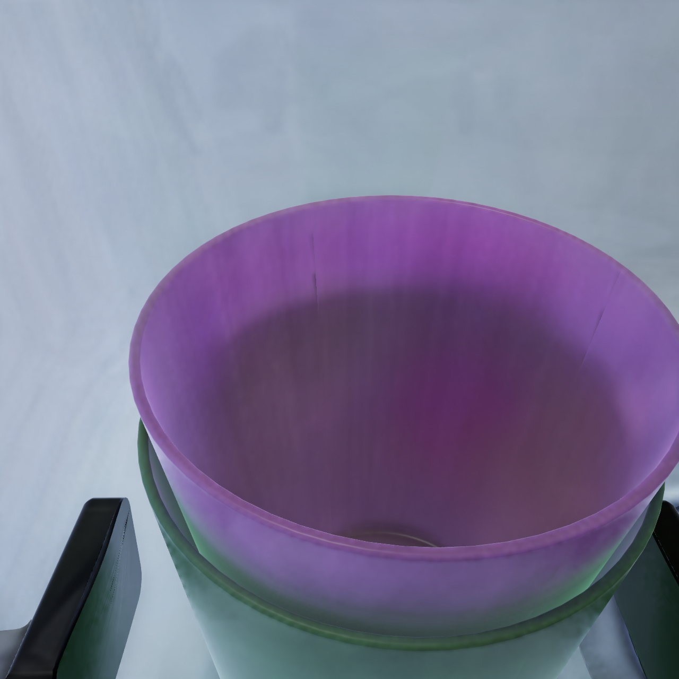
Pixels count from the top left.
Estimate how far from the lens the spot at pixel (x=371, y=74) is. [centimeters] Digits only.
22.5
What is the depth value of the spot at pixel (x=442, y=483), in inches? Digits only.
6.4
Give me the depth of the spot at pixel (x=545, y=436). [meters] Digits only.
0.140
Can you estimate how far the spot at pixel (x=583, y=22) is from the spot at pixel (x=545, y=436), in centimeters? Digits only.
13.4
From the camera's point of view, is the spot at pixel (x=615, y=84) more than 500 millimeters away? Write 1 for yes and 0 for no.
0
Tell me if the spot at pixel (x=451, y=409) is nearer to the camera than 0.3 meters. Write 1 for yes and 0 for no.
1
